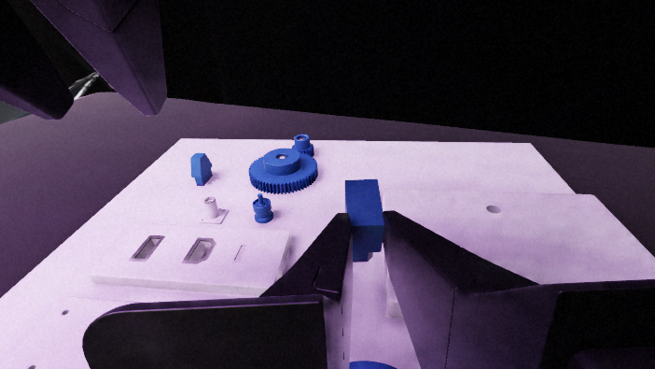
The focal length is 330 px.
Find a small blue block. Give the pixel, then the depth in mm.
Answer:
[203,175], 290 mm

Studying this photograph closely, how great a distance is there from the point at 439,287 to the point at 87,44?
3.54 inches

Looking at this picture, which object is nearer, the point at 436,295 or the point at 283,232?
the point at 436,295

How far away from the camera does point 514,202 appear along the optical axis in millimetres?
234

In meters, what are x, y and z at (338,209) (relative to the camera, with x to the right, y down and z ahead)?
(0.008, 0.020, 0.257)

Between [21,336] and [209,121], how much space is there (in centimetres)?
31.5

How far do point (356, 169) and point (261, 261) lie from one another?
0.458ft

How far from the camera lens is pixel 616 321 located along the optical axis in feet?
0.124

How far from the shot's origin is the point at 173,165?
1.079 ft

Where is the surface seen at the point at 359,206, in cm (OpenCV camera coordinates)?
(1.1, 0.8, 11.1)

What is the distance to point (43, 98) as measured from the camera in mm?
96

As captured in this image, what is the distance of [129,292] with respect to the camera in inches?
7.75

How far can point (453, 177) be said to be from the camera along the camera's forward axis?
289mm

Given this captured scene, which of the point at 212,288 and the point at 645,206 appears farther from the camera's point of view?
the point at 645,206

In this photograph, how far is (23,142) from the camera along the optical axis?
408mm

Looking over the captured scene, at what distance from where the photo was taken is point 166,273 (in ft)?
0.647

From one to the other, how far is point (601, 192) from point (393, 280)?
0.887ft

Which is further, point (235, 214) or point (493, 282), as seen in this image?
point (235, 214)

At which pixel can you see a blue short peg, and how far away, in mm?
(266, 215), 245 mm
